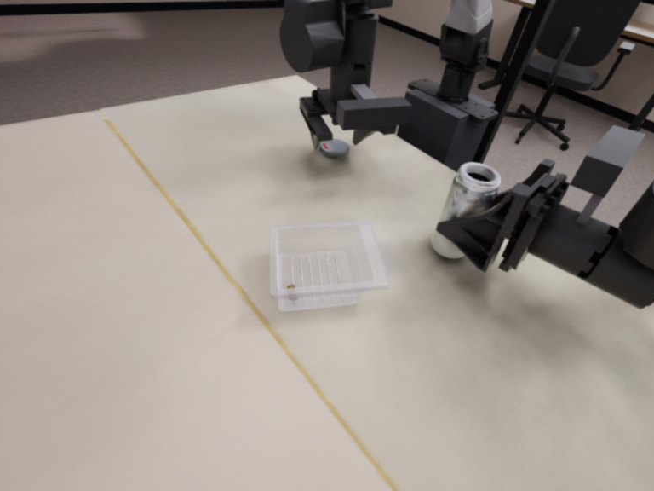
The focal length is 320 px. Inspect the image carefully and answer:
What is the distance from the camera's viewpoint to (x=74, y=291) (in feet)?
1.158

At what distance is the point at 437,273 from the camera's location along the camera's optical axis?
38.5cm

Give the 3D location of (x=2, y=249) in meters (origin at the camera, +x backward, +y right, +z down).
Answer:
(-0.388, -0.339, 0.004)

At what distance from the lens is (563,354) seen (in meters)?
0.314

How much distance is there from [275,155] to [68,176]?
10.86 inches

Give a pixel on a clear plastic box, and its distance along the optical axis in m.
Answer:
[325, 260], 0.391 m

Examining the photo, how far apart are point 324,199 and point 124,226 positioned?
24.8 cm

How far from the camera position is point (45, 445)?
0.261m

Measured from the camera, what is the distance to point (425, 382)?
0.293 m

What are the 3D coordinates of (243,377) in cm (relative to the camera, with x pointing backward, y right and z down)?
(-29.6, -7.1, 11.6)

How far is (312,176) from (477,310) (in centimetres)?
31.0

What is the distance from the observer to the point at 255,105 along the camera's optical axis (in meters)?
0.670

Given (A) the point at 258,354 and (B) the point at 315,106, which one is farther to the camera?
(B) the point at 315,106

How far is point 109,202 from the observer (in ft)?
1.468

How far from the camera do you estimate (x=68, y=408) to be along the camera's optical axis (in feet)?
0.913

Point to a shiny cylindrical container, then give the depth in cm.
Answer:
[470, 181], 32.2 cm

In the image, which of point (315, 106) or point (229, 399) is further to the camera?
point (315, 106)

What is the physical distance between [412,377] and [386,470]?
0.079 metres

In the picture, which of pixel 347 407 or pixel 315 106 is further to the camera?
pixel 315 106
